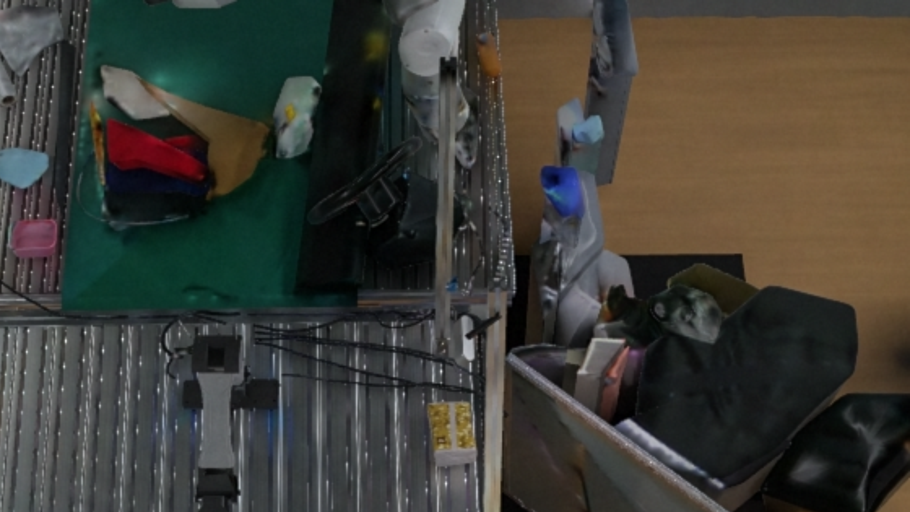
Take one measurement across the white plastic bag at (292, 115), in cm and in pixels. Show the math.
True size ≈ 9.2 cm
Edge pixels: (274, 110), (311, 122)
Apparent size = √((311 - 274)² + (122 - 110)²) = 39 px
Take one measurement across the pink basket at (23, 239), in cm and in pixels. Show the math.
True size ≈ 10.6 cm
Edge pixels: (8, 238), (56, 238)
Apparent size = 56 - 8 = 48 px
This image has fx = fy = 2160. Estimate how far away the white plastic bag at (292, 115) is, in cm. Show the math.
Depth = focal length · true size / apparent size = 2160 · 9.2 / 39 = 509.5 cm
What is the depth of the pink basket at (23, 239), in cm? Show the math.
Depth = focal length · true size / apparent size = 2160 · 10.6 / 48 = 477.0 cm
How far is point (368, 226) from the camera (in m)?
4.742
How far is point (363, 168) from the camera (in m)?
4.810
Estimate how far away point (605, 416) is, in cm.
489.7
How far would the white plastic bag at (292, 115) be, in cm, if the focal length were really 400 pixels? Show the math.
Depth = focal length · true size / apparent size = 400 · 9.2 / 39 = 94.4 cm
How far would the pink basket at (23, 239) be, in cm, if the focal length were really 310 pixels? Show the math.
Depth = focal length · true size / apparent size = 310 · 10.6 / 48 = 68.5 cm
